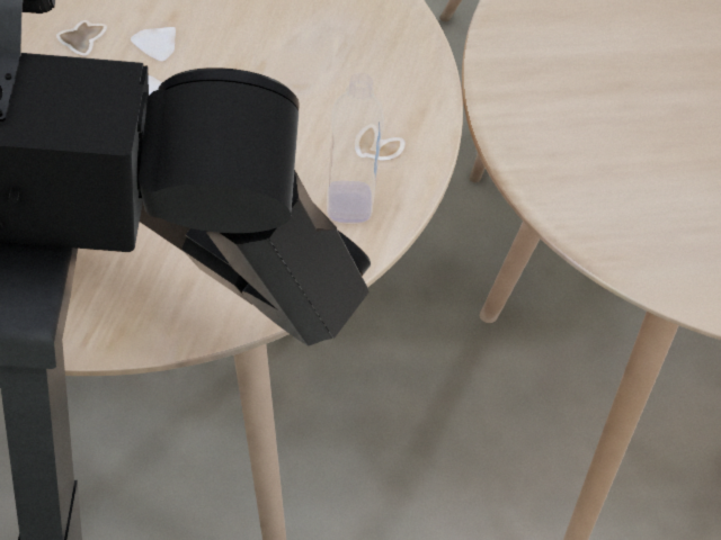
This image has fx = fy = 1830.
Q: How far apart are the surface at (277, 199) and the clear plastic bottle near (344, 174) in real space, point to point in meters? Number only.
A: 0.66
Q: Check the photo: how much farther is the white paper scrap near (153, 45) than the surface at (277, 199) in meters? Number only.
A: 0.90
Q: What's the distance to the clear plastic bottle near (344, 174) from the camera position in meters? Number only.
A: 2.14
Q: Measure how far the brown sticker near (79, 41) and the white paper scrap near (153, 45) are from each other. (in meters) Number only.
A: 0.10
Q: From where this photo was taken, how far away is the brown sticker near (79, 41) in meters? Number only.
A: 2.38
